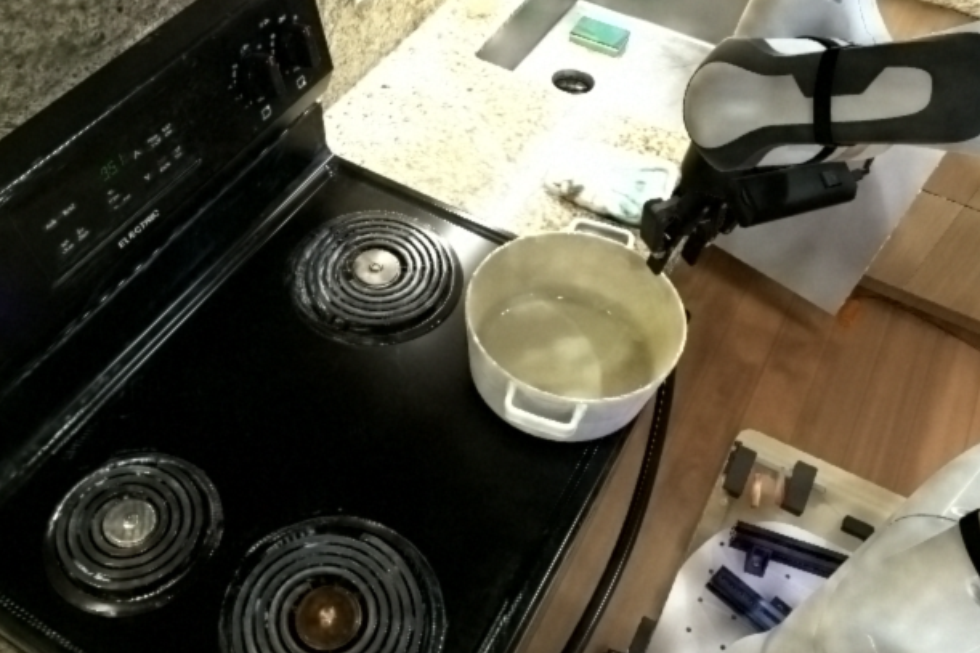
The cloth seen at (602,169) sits 131.7cm from the camera.
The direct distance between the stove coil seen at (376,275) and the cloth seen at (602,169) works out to 43.4cm.
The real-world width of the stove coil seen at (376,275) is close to 19.1cm.
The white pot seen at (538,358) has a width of 25.5cm.
